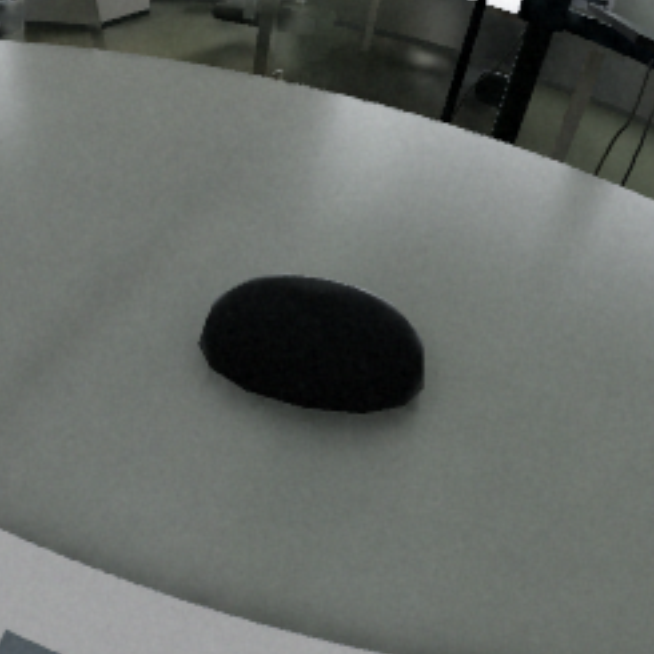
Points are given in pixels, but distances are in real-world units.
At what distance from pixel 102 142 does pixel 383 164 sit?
0.19 m

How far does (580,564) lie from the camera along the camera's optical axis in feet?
0.58

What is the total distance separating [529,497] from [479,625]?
58mm

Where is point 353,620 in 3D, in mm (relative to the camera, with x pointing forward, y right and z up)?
(153, 8, -85)

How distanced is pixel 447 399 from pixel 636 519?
3.66 inches

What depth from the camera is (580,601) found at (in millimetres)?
166

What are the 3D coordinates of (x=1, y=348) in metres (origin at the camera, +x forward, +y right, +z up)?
(0.207, -0.131, -0.007)

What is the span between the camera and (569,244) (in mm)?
359

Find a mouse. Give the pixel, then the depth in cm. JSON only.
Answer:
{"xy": [353, 337], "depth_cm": 20.5}

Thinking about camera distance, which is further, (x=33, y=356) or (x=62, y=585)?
(x=33, y=356)

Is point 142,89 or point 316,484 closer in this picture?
point 316,484

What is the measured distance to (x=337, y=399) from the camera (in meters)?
0.21

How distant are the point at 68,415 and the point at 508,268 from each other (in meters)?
0.24

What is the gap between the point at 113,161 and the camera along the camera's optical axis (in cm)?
33.8

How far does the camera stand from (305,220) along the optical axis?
31.6cm

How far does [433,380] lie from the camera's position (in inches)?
9.31

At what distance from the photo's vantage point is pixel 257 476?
186mm

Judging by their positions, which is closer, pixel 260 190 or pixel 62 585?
pixel 62 585
